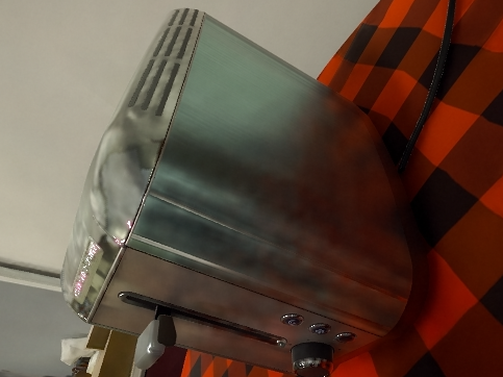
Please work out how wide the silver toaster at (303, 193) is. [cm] 17.7 centimetres
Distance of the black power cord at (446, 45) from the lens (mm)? 240 millimetres
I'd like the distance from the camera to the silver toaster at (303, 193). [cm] 15.8 centimetres
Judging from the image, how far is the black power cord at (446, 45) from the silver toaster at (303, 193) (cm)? 18.2 centimetres
